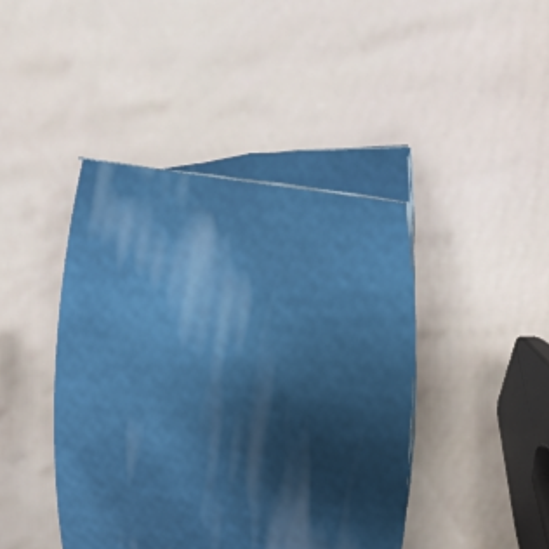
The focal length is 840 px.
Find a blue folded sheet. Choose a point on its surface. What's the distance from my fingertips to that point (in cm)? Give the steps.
Where the fingertips would meet: pixel (236, 355), depth ≈ 11.8 cm
Blue folded sheet: pixel (257, 358), depth ≈ 12.4 cm
Forward = object depth - fingertip depth = 12.4 - 11.8 = 0.6 cm
Right of the fingertips ≈ 0.3 cm
Down from the fingertips ≈ 0.1 cm
Total distance = √(forward² + right² + down²) = √(0.6² + 0.3² + 0.1²) = 0.7 cm
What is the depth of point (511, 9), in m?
0.127
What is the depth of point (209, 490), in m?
0.127
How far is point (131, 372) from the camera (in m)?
0.127
